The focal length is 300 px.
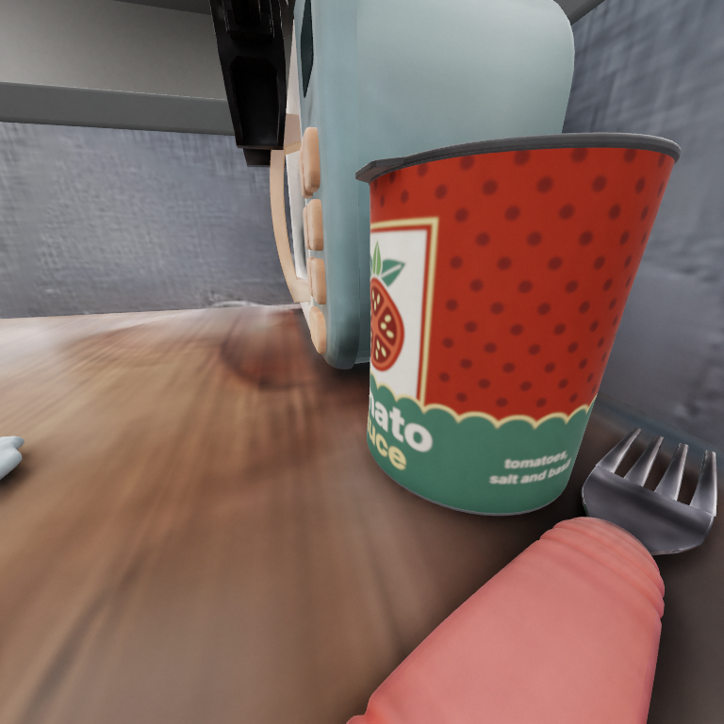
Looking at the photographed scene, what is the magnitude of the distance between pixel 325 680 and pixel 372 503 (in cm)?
3.4

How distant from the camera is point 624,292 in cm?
5.8

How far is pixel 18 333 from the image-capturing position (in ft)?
0.735

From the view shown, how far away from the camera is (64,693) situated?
0.044m

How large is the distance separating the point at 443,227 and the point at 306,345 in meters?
0.149

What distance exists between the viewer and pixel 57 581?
5.9 cm

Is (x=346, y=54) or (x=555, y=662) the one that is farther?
(x=346, y=54)

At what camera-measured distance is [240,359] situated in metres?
0.170

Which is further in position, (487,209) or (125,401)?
(125,401)

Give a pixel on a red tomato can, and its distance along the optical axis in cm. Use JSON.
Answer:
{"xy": [552, 261], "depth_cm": 5.0}

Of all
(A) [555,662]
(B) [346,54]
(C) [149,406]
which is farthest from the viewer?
(C) [149,406]

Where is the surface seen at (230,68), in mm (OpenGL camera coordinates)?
(-55, 124, -124)

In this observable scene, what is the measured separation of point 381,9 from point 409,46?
12 millimetres

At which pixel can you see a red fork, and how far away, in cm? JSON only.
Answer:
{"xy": [587, 633], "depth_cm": 3.8}

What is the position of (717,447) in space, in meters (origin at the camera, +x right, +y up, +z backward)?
(0.115, -0.028, -0.096)

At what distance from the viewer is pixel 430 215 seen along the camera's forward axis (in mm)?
54

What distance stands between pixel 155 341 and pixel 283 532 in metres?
0.189

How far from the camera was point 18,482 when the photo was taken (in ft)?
0.275

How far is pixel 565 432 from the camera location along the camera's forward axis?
65 millimetres
